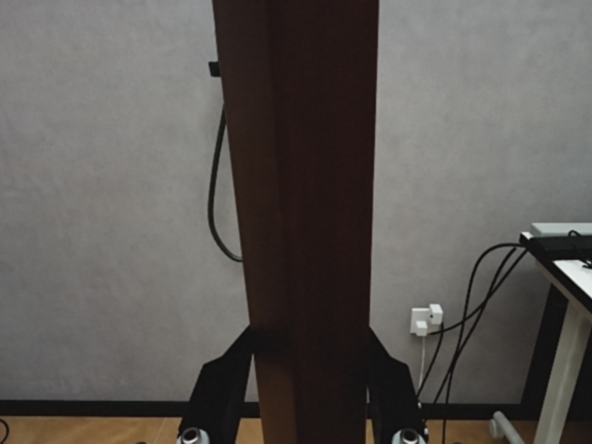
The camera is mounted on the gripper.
distance from camera to pixel (332, 64) (inches) = 4
depth reading for pixel (180, 235) (inches) = 44
pixel (172, 242) distance from lens (inches) = 44
camera-to-pixel (574, 285) distance (inches) = 27
pixel (403, 280) ↔ pixel (180, 235) distance (inches) = 25
